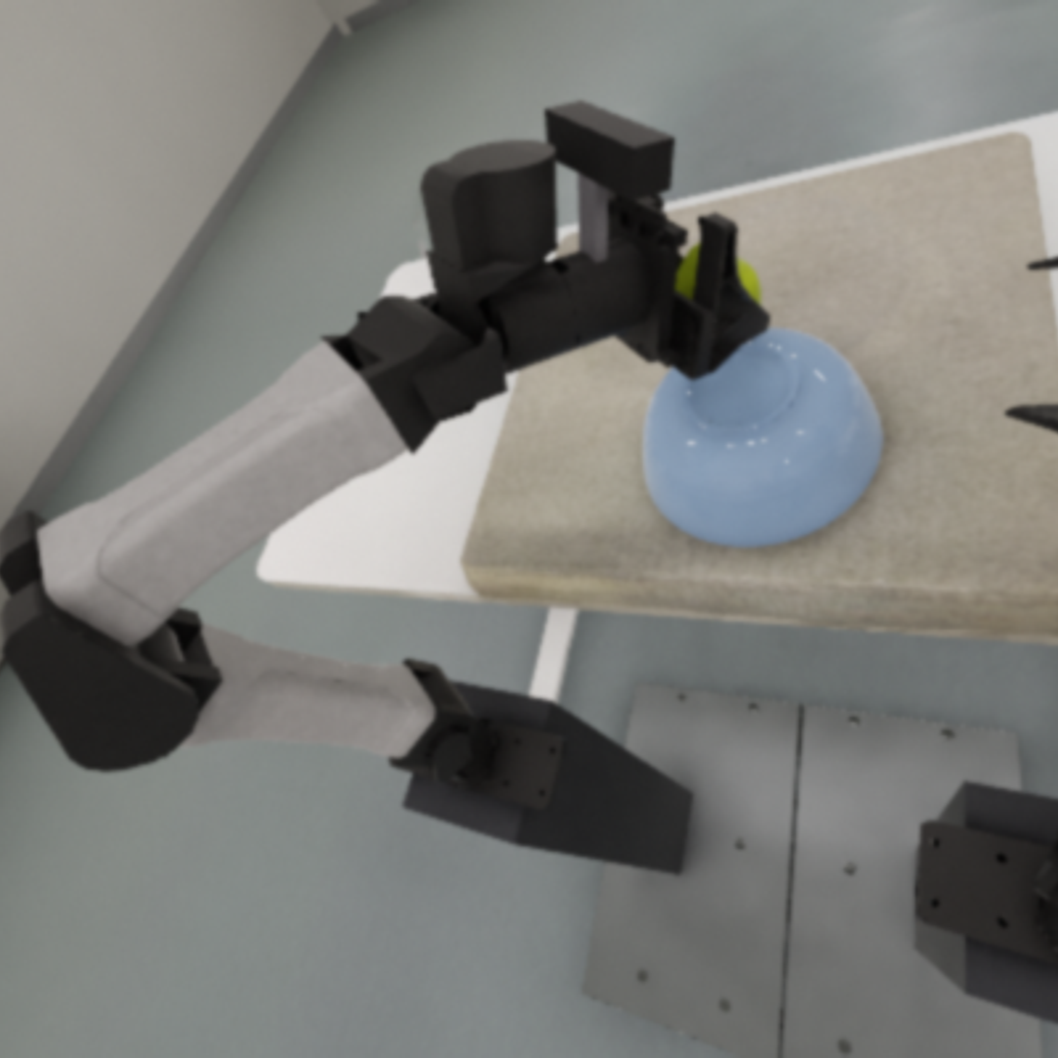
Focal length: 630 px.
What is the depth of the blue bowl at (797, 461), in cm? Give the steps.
Actual span ≈ 18.5 cm
Edges: (648, 489), (869, 397)
Apparent span = √((869 − 648)² + (489 − 397)²) = 239 px
Distance from the camera = focal length × actual span ÷ apparent span = 630 × 18.5 ÷ 239 = 48.8 cm
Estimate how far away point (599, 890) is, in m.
1.192
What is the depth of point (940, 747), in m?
1.067
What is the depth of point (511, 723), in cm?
66.7
